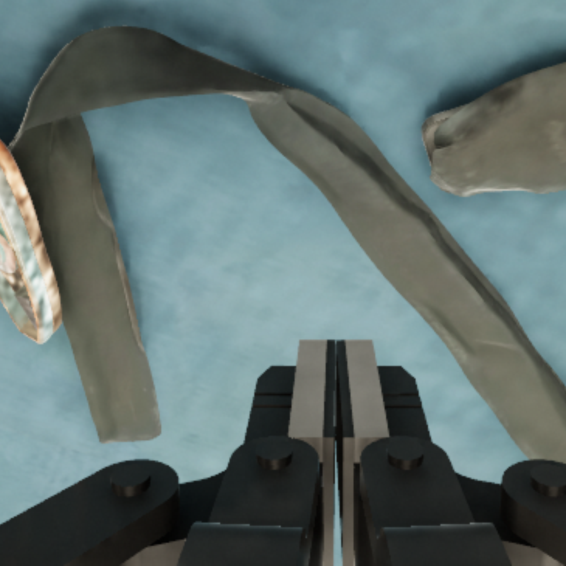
Question: What is the remaining forward travel for the fingers to reach the spot at pixel <438, 286>? Roughly is fine.
Answer: 13 cm

Question: left or right for the spot at pixel <438, 286>
Answer: Right

